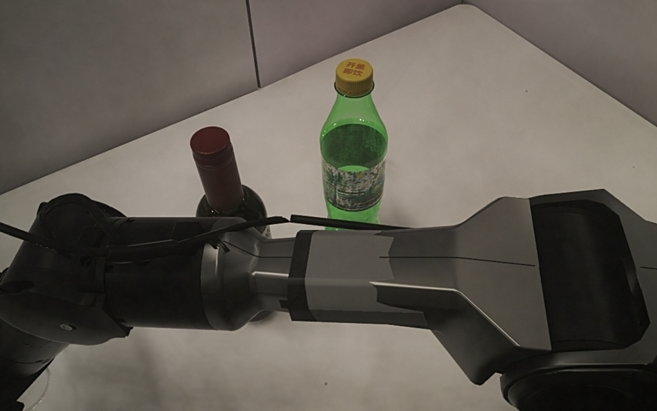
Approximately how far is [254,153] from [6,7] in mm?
311

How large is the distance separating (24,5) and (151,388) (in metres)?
0.404

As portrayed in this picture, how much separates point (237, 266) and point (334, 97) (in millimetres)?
560

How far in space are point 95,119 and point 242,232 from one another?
50.3cm

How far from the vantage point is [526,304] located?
22.8 cm

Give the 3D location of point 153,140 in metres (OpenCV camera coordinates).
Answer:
(-0.237, -0.087, 0.734)

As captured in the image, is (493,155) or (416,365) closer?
(416,365)

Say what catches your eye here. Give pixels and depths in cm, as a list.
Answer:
- green soda bottle (355, 140): 45.9 cm

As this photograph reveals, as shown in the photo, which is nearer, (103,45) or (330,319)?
(330,319)

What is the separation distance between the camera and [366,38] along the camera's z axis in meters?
0.856

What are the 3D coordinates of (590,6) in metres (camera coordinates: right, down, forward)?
(0.353, -0.268, 0.730)

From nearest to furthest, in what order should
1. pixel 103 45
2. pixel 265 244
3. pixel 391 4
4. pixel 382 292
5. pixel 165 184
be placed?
pixel 382 292
pixel 265 244
pixel 103 45
pixel 165 184
pixel 391 4

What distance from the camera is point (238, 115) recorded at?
760 mm

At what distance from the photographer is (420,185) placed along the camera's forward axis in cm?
67.0

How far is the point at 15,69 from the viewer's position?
0.588 m

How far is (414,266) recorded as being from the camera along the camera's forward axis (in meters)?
0.242

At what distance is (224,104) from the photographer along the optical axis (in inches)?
30.51

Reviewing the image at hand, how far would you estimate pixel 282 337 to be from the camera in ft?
1.806
